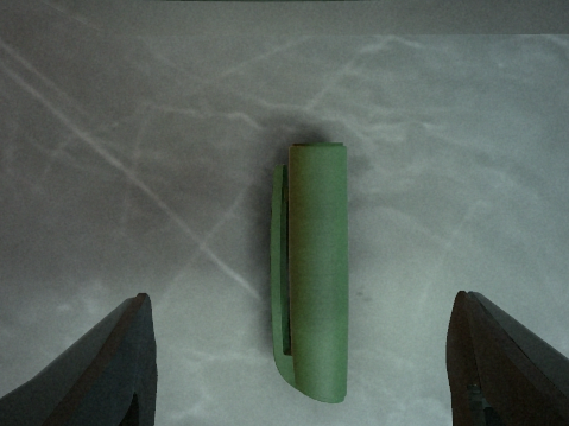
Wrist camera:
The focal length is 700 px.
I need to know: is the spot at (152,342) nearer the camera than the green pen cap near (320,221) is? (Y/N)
Y
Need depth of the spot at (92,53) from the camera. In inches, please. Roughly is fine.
6 inches.
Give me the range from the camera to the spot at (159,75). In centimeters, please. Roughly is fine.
16 centimeters, roughly.
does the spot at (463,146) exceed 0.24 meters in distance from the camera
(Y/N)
N
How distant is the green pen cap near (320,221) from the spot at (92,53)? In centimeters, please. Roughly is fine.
About 7 centimeters apart.
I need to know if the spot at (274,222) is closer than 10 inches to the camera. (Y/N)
Y
